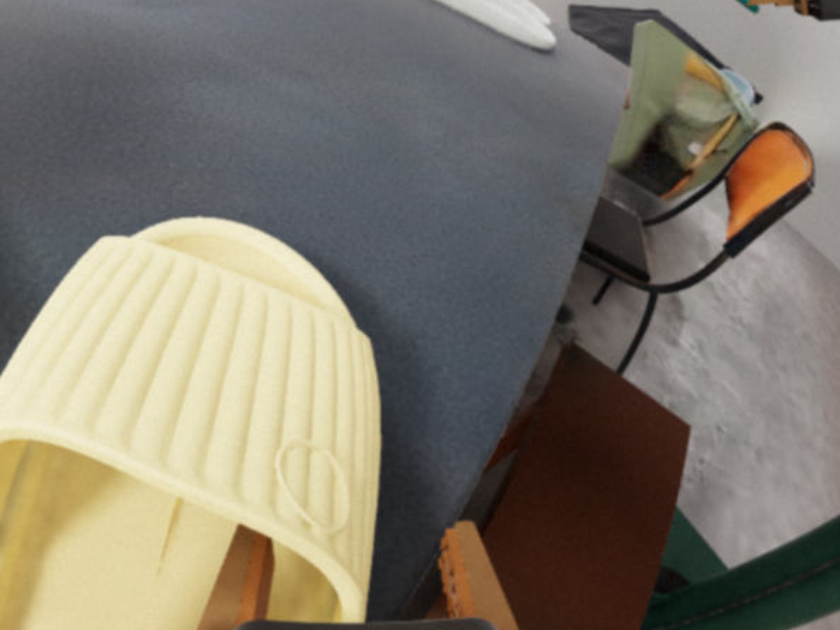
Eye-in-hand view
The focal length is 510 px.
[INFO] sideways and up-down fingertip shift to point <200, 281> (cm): left by 4; up by 5
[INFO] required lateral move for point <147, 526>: left
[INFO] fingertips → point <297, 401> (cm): 4
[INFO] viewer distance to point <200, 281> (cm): 13
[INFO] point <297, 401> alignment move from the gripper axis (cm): left by 1; up by 3
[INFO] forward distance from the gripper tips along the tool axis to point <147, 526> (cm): 1
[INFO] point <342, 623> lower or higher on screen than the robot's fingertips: lower
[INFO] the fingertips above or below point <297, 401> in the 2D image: below
